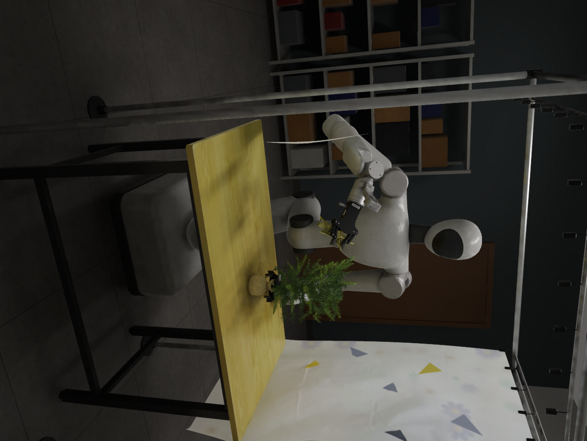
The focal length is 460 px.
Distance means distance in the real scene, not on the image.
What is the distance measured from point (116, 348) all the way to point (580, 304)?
181.7cm

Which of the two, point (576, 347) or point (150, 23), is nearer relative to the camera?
point (576, 347)

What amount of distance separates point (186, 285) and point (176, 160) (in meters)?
1.535

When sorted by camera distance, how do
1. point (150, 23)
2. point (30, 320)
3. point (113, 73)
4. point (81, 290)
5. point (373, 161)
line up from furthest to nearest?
point (150, 23)
point (113, 73)
point (81, 290)
point (30, 320)
point (373, 161)

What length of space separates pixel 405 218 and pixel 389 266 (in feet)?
0.669

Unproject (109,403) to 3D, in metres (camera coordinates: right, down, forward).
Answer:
(-0.674, 0.667, 1.675)

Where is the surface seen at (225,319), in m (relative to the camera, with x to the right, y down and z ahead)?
(-0.211, 0.307, 1.418)

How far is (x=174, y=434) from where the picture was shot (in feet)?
8.378

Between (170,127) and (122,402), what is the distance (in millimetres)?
1473

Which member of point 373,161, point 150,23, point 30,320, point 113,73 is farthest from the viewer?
point 150,23

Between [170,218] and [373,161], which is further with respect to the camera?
[170,218]

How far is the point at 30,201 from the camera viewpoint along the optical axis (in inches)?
63.57

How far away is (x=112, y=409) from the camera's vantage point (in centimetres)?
203.7

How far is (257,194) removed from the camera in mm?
1716

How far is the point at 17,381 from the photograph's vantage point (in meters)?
1.555

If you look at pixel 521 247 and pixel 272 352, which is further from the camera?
pixel 272 352

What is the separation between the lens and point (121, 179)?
2.118 m

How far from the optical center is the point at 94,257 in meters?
1.935

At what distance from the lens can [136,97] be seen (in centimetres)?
223.5

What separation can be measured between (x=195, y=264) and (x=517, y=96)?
1.652 m

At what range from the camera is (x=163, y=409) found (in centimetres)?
161.8

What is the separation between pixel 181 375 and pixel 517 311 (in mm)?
1826

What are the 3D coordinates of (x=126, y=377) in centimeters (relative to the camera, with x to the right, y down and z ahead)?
(-78.1, 73.2, 213.9)
